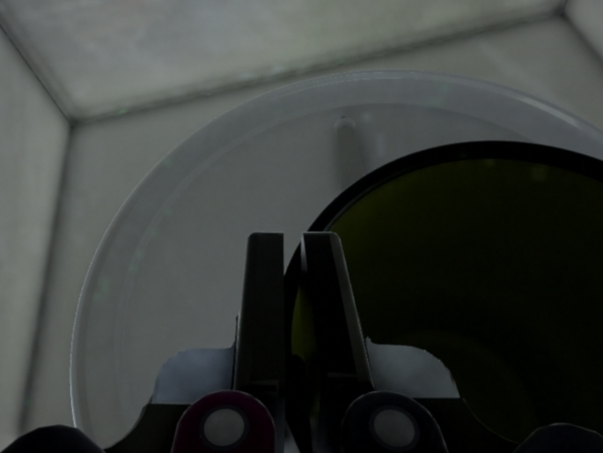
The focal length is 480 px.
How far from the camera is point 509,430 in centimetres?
17.5

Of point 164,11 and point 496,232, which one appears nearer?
point 496,232

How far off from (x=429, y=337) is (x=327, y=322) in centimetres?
13.1

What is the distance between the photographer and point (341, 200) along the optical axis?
10.5 centimetres

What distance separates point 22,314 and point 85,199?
3.25 inches

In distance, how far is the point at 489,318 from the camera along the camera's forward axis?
7.35 inches

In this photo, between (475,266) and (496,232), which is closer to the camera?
(496,232)

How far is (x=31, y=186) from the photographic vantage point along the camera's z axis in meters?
0.269

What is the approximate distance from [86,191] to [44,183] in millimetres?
25

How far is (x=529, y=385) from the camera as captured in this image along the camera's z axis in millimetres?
180

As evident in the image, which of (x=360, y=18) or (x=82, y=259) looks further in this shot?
(x=360, y=18)

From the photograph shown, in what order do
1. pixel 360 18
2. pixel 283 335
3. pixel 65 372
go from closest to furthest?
pixel 283 335
pixel 65 372
pixel 360 18

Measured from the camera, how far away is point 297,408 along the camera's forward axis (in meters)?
0.085

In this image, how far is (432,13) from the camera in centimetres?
31.6

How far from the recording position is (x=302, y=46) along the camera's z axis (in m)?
0.318

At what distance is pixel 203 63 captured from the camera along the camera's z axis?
31.6 centimetres

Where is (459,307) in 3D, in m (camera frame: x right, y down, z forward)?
(0.060, 0.031, 0.190)

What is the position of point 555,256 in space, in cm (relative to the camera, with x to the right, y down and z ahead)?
(7.5, 0.9, 14.9)

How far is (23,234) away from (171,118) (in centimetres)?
12.2

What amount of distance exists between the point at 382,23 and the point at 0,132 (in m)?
0.238

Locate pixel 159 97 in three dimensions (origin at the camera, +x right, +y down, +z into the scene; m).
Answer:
(-0.099, -0.090, 0.329)

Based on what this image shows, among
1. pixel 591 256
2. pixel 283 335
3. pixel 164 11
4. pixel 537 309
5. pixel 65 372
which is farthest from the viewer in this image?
pixel 164 11

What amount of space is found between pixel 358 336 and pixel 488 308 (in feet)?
0.424
